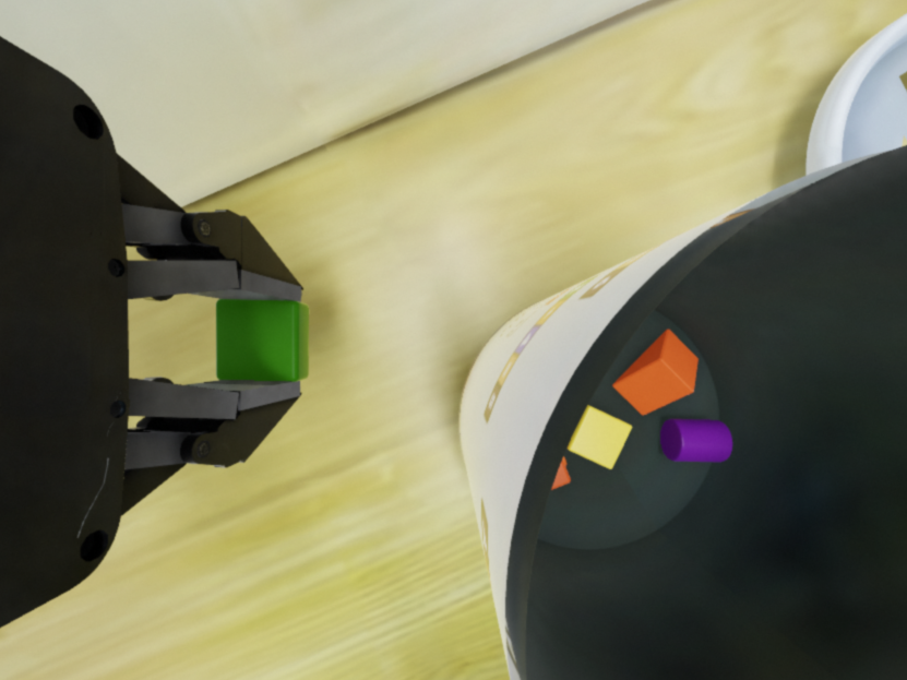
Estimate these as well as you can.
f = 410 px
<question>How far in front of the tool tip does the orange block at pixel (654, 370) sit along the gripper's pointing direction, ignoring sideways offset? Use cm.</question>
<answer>12.8 centimeters</answer>
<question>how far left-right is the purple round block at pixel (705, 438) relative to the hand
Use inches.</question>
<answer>8.6 inches right</answer>
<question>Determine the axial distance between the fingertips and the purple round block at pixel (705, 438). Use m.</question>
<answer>0.128 meters</answer>
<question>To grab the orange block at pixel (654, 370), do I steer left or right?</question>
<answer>right</answer>
